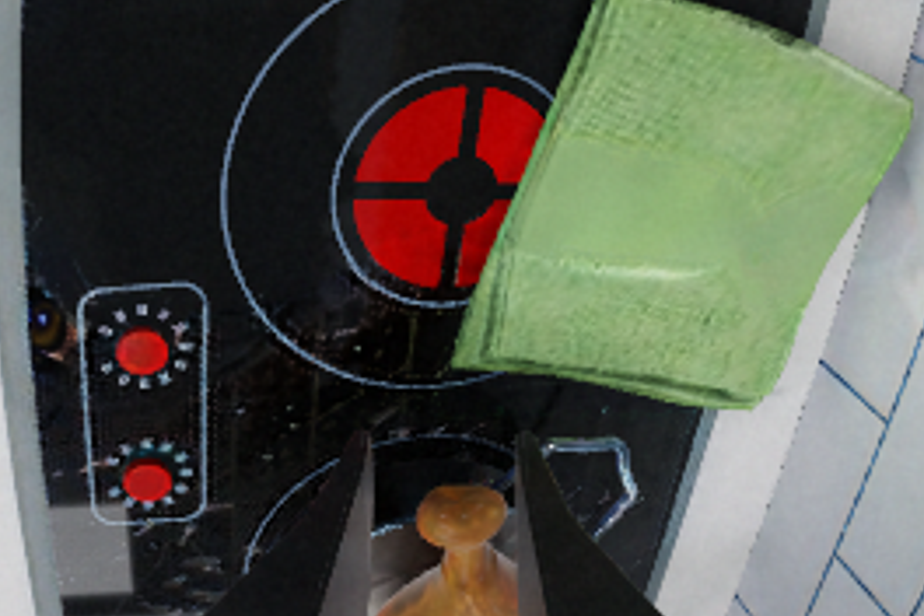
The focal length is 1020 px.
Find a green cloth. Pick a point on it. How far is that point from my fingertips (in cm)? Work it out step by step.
Where the fingertips would meet: at (444, 459), depth ≈ 18.2 cm
Green cloth: at (621, 197), depth ≈ 23.7 cm
Ahead = object depth - fingertip depth = 23.7 - 18.2 = 5.5 cm
Right of the fingertips ≈ 4.0 cm
Down from the fingertips ≈ -5.2 cm
Total distance = sqrt(ahead^2 + right^2 + down^2) = sqrt(5.5^2 + 4.0^2 + (-5.2)^2) = 8.6 cm
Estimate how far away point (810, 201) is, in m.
0.259
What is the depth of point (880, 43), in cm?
25.7
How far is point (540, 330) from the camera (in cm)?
24.9
